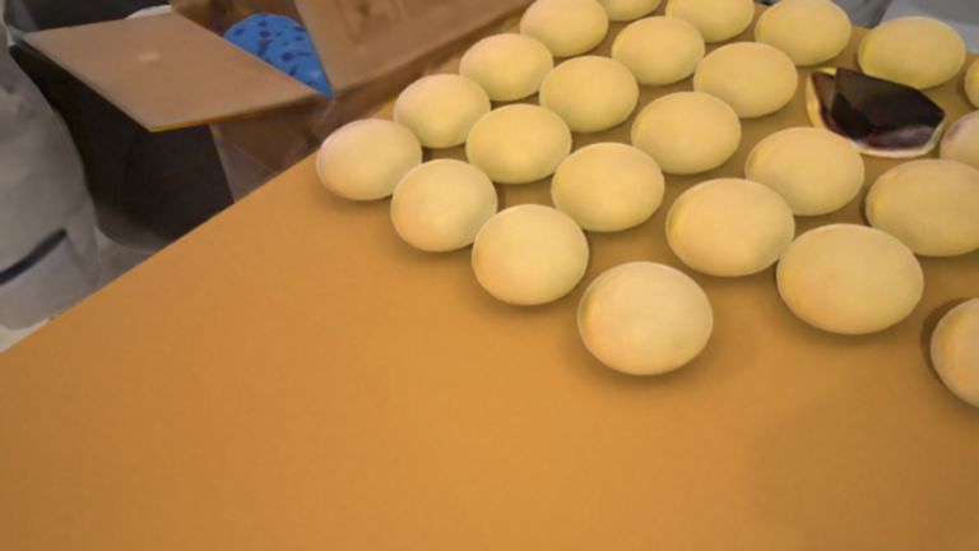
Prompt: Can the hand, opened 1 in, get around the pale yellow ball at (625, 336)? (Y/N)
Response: N

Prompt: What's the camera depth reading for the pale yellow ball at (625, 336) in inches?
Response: Roughly 12 in

